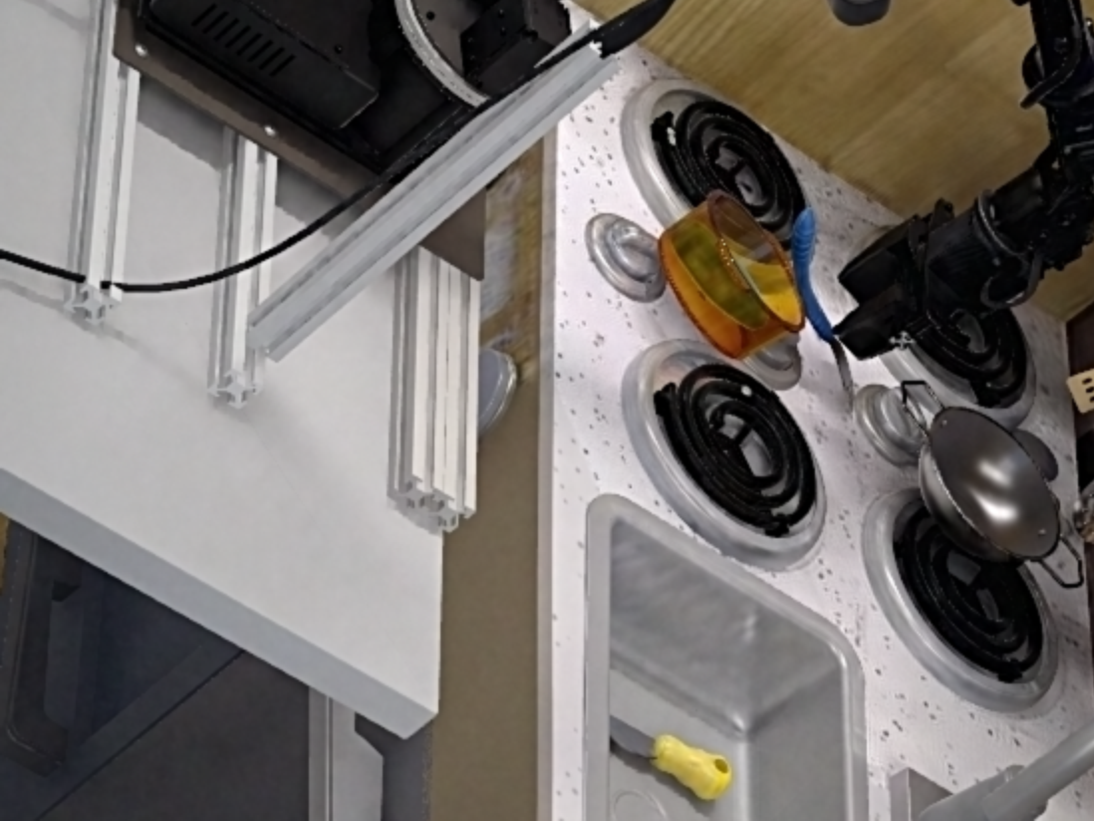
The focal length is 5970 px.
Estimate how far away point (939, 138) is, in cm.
331.8
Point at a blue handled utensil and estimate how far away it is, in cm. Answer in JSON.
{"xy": [802, 246], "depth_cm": 313.5}
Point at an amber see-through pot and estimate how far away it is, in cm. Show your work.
Pixel: (722, 220)
Opposite edges: (689, 213), (775, 342)
Size in pixels = √((775 − 689)² + (342 − 213)²) = 155 px
Real size ≈ 8.1 cm
Distance from the camera = focal length × real size / size in pixels = 5970 × 8.1 / 155 = 312.0 cm
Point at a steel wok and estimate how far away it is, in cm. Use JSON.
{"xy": [975, 483], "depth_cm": 320.9}
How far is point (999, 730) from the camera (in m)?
3.137
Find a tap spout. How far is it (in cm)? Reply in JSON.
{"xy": [1077, 752], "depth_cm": 284.1}
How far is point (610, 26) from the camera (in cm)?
268.5
